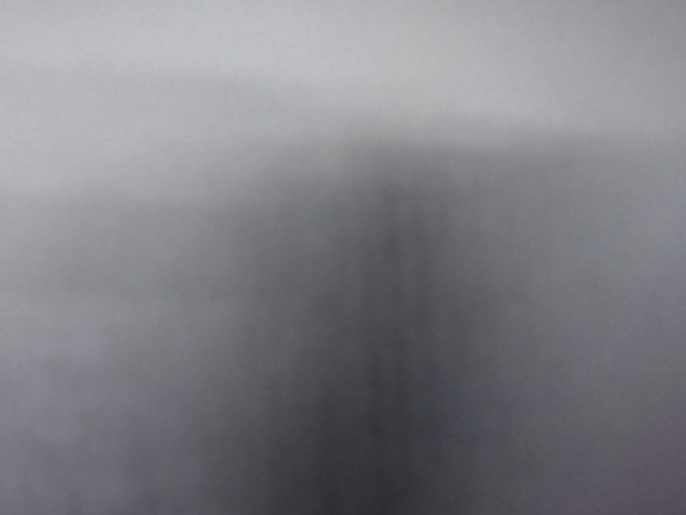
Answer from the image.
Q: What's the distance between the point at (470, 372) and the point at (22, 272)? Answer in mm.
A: about 48 millimeters
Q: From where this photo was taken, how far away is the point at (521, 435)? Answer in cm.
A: about 12.0 centimeters
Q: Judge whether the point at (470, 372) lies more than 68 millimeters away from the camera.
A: yes
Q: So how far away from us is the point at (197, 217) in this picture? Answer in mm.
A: about 110 millimeters
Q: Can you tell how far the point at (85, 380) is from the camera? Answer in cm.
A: about 11.4 centimeters
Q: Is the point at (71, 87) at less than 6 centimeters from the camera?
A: no
